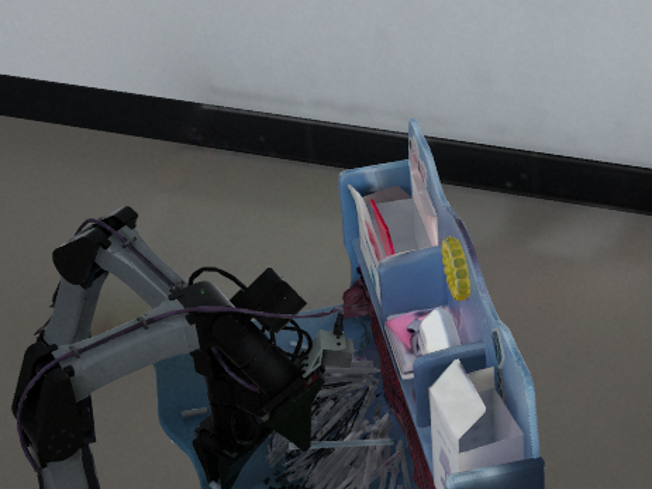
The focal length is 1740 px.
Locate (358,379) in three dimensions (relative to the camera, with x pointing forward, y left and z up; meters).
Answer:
(2.791, -0.052, -0.217)

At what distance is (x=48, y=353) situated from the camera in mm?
2196

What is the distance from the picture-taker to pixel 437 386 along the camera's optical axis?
7.547 feet

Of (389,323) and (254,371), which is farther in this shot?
(389,323)

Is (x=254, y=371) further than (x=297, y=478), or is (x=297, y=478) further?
(x=297, y=478)

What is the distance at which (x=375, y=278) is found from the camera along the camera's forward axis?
275.4cm

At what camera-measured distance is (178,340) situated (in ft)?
7.32

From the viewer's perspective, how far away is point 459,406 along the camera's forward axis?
2257 mm

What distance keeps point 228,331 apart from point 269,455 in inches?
17.96

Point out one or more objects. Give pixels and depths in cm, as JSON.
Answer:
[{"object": "yellow round decoration", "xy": [455, 282], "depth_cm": 248.0}]

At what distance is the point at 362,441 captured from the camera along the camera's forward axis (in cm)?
239.0

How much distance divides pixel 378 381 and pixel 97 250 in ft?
1.77

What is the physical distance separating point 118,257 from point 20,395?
0.32m

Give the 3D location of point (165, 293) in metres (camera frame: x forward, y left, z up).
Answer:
(2.463, 0.227, -0.070)

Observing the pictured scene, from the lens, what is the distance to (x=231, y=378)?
246.0 centimetres

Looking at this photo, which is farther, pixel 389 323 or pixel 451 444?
pixel 389 323

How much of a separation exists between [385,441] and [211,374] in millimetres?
268

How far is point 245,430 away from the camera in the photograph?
254.7cm
